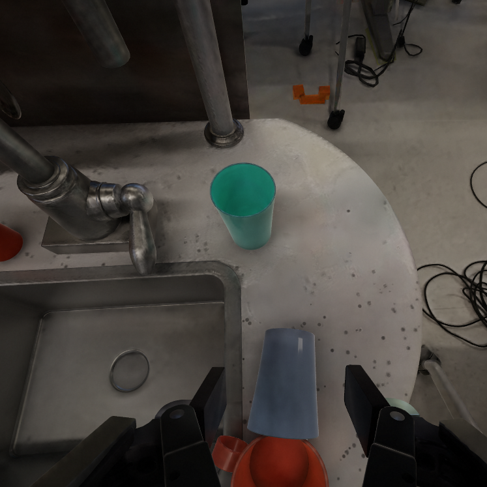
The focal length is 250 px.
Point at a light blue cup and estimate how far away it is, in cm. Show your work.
Location: (283, 354)
Opposite edges: (256, 383), (316, 383)
Apparent size = 316 - 256 = 60 px
Real size: about 4.1 cm
Distance from the camera = focal length * real size / apparent size = 250 * 4.1 / 60 = 17.1 cm
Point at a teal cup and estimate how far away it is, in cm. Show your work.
Location: (244, 207)
Opposite edges: (229, 165), (269, 238)
Apparent size = sqrt((269 - 229)^2 + (238 - 165)^2) = 83 px
Real size: about 7.1 cm
Distance from the camera = focal length * real size / apparent size = 250 * 7.1 / 83 = 21.4 cm
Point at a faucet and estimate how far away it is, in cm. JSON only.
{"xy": [24, 159], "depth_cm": 15.5}
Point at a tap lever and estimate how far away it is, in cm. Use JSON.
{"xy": [141, 257], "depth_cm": 20.2}
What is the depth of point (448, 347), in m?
0.759
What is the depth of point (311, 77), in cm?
112.3
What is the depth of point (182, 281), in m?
0.241
